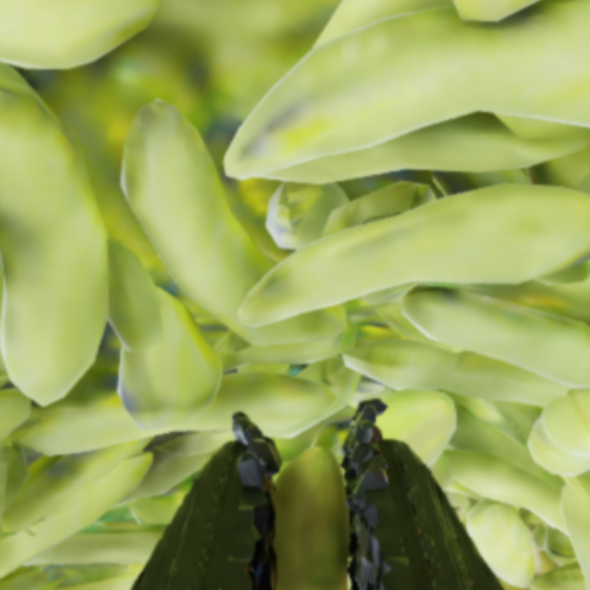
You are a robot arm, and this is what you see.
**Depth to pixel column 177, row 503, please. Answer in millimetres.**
roughly 217 millimetres

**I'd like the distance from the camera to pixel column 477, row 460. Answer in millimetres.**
roughly 159 millimetres

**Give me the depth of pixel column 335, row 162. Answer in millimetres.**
roughly 98 millimetres

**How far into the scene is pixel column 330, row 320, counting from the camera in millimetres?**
roughly 140 millimetres

